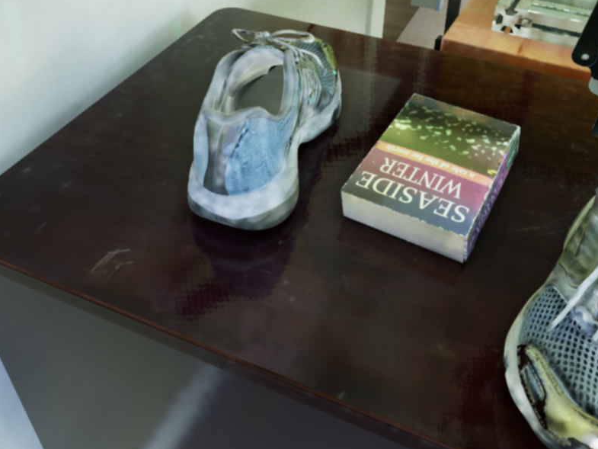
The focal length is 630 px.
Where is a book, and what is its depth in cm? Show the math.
Pixel: (426, 174)
Endpoints: (372, 147), (496, 197)
Size in the image = √((496 − 372)² + (197 − 147)²) = 134 px
True size ≈ 11.4 cm
Depth = focal length × true size ÷ size in the image = 630 × 11.4 ÷ 134 = 53.6 cm
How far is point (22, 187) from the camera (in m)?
0.558
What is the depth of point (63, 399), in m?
0.611
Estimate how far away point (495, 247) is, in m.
0.510
